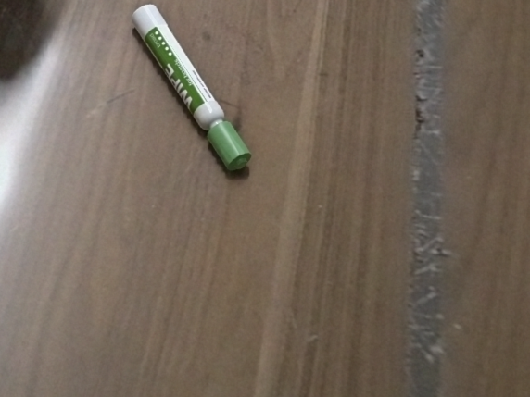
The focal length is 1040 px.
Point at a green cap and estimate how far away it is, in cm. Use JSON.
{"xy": [233, 143], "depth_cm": 60.4}
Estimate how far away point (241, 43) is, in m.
0.679
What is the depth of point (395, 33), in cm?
71.2
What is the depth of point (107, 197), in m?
0.584
